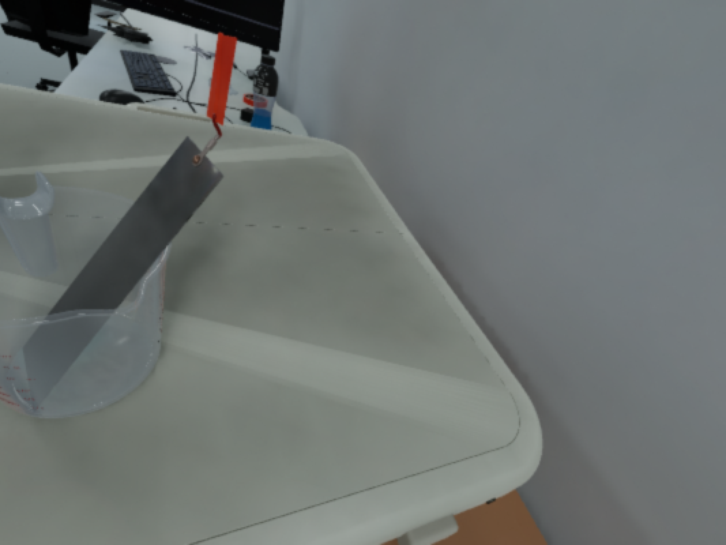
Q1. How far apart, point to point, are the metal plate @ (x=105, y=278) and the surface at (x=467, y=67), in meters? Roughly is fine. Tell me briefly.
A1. That's roughly 0.59 m.

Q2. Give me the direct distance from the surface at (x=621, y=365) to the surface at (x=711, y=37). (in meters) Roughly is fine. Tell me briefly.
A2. Close to 0.31 m.

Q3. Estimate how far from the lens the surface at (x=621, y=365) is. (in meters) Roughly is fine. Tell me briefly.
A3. Roughly 0.36 m.

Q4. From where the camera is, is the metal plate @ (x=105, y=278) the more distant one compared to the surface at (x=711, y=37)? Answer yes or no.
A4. no

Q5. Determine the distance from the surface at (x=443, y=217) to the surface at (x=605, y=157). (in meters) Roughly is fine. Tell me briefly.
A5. Best guess: 0.27 m.

